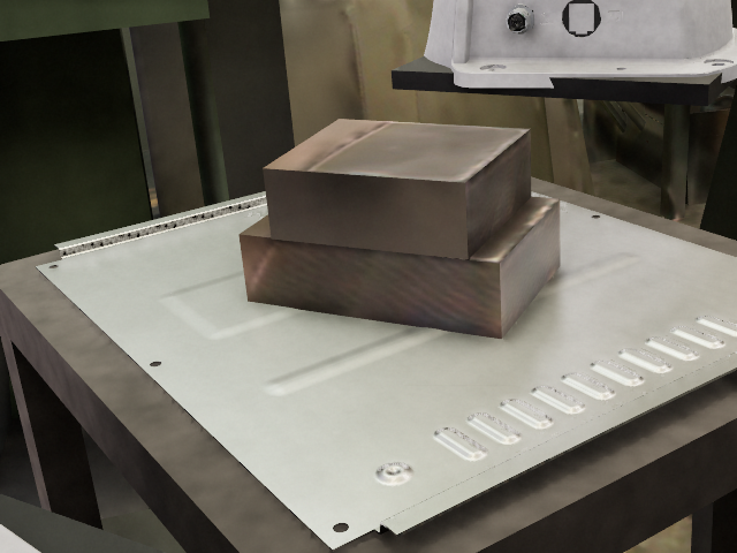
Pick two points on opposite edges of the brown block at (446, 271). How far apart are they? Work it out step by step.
True size ≈ 13.3 cm
Opposite edges: (245, 286), (560, 264)
Size in the image = √((560 - 245)² + (286 - 264)²) = 316 px
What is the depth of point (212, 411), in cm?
35.2
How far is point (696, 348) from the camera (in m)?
0.366
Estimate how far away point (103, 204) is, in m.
1.240
